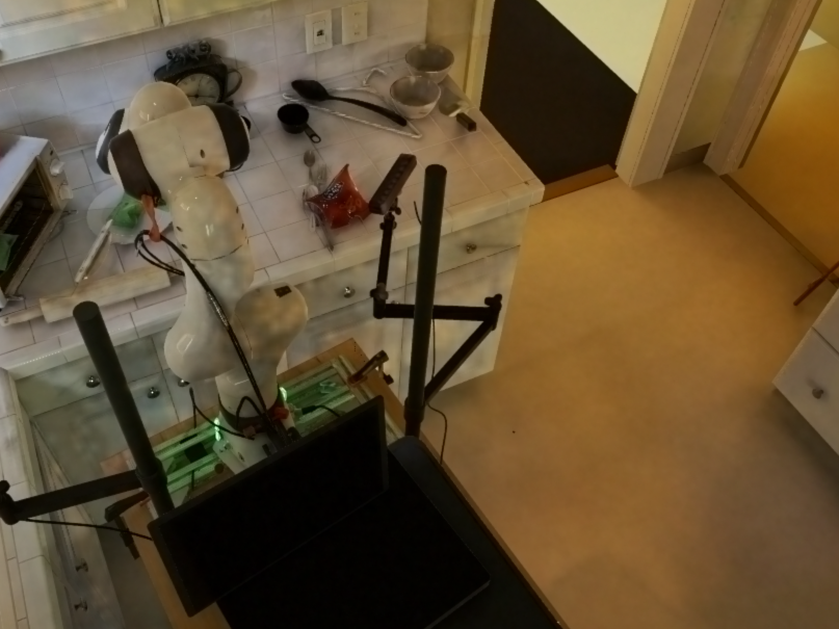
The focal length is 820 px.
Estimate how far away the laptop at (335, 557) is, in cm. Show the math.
True span ≈ 37.1 cm
Endpoints: (226, 623), (430, 501)
Apparent span = √((430 - 226)² + (623 - 501)²) = 238 px
Depth = focal length · true span / apparent span = 820 · 37.1 / 238 = 127.8 cm
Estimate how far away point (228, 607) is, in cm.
124.7
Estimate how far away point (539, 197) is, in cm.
206.3
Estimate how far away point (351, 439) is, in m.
1.208
